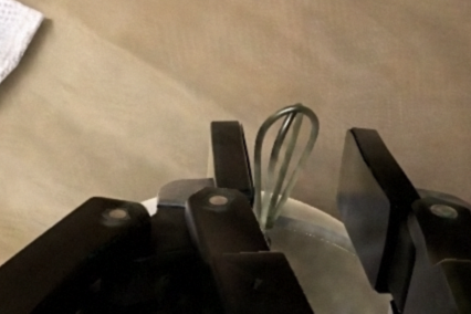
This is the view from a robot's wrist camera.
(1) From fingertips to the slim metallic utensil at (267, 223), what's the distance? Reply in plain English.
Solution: The straight-line distance between the gripper tips and the slim metallic utensil at (267, 223) is 0.030 m.
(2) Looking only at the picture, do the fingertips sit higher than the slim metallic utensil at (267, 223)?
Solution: Yes.
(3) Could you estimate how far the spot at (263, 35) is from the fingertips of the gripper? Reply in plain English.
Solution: The distance separating the spot at (263, 35) from the fingertips is 0.069 m.
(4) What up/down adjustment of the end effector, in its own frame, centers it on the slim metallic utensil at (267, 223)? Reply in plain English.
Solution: In the gripper frame, the vertical correction needed to align with the slim metallic utensil at (267, 223) is 0.026 m down.
